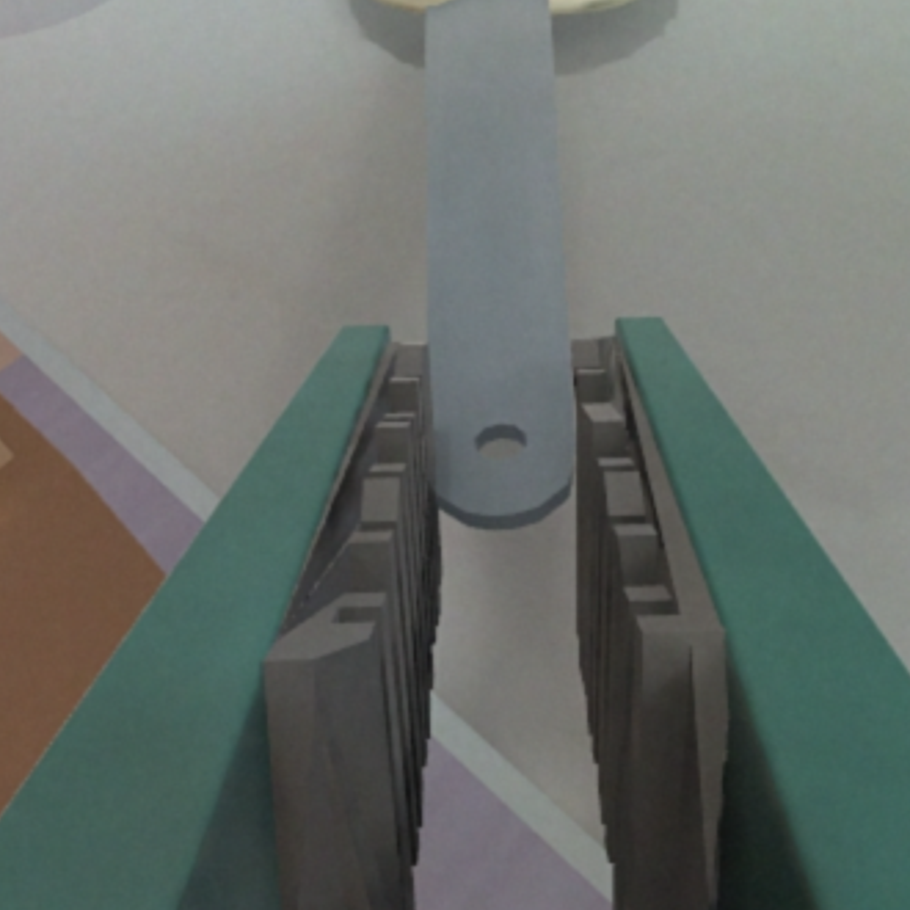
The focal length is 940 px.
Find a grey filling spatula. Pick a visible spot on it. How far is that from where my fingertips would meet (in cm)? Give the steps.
Where the fingertips would meet: at (506, 456), depth: about 8.3 cm
Grey filling spatula: at (503, 142), depth: about 13.1 cm
Ahead = object depth - fingertip depth = 13.1 - 8.3 = 4.8 cm
Right of the fingertips: about -0.1 cm
Down from the fingertips: about -4.2 cm
Distance = sqrt(ahead^2 + right^2 + down^2) = sqrt(4.8^2 + (-0.1)^2 + (-4.2)^2) = 6.4 cm
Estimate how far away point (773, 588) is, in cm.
4.2
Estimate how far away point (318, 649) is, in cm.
3.9
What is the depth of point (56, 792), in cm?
3.2
